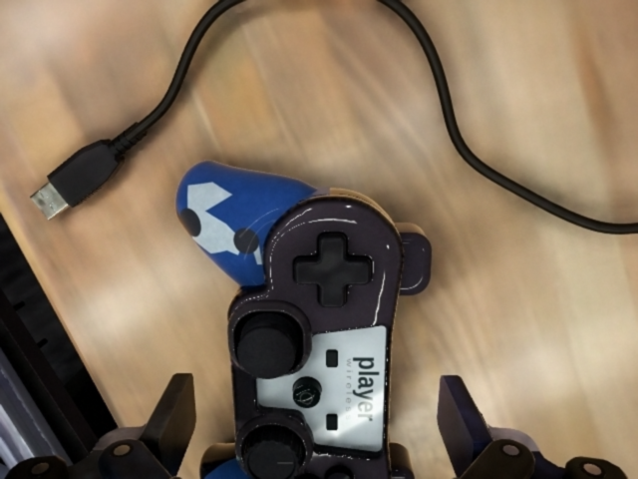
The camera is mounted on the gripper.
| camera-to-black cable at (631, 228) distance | 18.1 centimetres |
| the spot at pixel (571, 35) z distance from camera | 17.7 centimetres |
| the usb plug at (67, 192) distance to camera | 20.5 centimetres |
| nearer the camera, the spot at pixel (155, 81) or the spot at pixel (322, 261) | The spot at pixel (322, 261) |
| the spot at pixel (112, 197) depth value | 21.3 centimetres |
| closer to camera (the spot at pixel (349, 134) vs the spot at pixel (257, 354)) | The spot at pixel (257, 354) |
